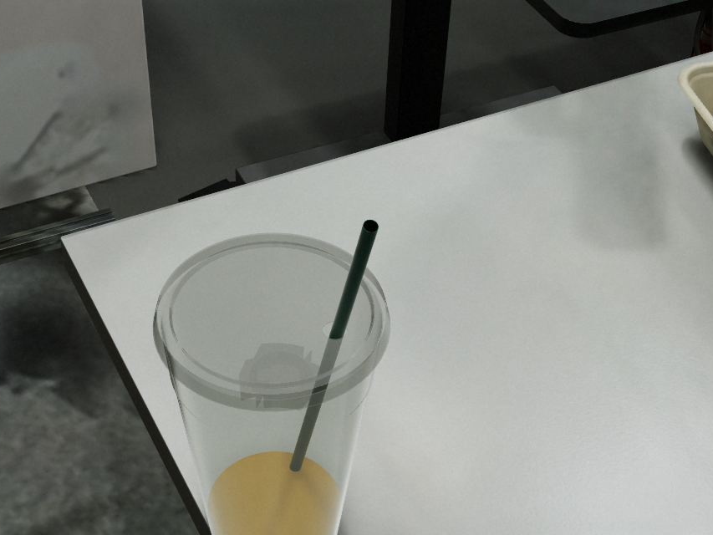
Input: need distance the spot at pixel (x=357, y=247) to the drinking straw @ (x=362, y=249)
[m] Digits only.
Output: 0.003
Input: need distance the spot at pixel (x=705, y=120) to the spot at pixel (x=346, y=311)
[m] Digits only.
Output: 0.430
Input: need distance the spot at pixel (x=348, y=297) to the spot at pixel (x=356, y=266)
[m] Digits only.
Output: 0.023
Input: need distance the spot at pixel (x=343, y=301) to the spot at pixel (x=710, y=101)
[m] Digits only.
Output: 0.497
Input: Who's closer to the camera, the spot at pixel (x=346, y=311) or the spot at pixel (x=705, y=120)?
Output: spot at pixel (x=346, y=311)
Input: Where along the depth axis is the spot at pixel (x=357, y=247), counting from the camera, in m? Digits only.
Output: 0.501
